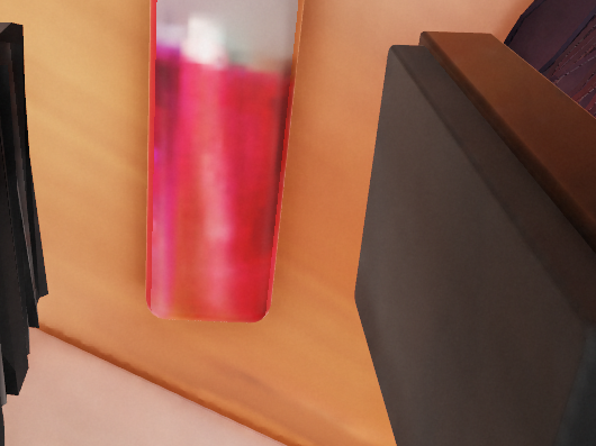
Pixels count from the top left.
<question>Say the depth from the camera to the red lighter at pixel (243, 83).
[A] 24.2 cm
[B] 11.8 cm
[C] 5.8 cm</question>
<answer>B</answer>
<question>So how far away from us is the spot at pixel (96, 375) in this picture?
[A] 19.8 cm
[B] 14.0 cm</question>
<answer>B</answer>
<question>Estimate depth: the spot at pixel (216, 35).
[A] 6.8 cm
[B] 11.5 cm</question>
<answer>B</answer>
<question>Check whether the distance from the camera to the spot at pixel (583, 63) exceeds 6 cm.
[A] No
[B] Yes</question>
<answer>B</answer>
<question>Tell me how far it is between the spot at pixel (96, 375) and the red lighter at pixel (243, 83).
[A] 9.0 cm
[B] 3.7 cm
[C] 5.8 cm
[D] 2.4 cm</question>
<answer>C</answer>
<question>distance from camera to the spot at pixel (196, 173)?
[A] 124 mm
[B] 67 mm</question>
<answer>A</answer>
